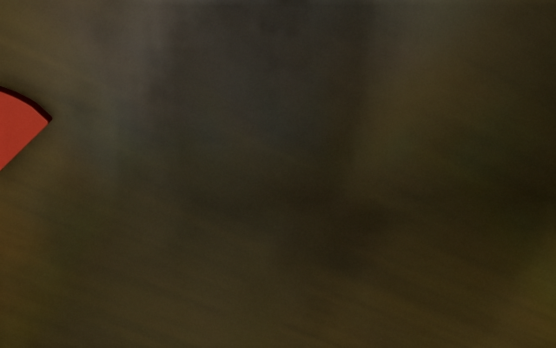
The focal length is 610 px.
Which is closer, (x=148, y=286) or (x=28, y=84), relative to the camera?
(x=28, y=84)

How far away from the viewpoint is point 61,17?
0.139m

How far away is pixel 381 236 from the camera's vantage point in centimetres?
16.1

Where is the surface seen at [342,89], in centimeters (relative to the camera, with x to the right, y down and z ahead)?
(1.5, -2.0, 14.4)

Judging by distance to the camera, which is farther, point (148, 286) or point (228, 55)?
point (148, 286)

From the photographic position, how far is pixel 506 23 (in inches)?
5.40

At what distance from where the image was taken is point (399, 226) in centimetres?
16.0

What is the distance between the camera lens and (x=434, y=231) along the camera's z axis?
0.160m

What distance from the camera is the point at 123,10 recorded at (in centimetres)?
13.8

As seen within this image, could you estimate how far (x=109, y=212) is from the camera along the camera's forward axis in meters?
0.159

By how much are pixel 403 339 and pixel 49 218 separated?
0.337ft

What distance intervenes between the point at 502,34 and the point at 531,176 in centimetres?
3.7

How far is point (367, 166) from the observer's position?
153 mm

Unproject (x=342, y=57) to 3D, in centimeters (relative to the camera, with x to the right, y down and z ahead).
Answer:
(1.5, -2.7, 14.1)

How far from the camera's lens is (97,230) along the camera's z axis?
162 mm

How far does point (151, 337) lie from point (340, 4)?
10.6 cm

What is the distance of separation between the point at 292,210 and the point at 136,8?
0.203ft

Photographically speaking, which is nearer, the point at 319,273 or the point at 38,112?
the point at 38,112

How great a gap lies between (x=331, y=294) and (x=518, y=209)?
0.177 feet

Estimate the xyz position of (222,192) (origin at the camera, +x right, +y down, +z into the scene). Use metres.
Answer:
(-0.014, 0.005, 0.156)
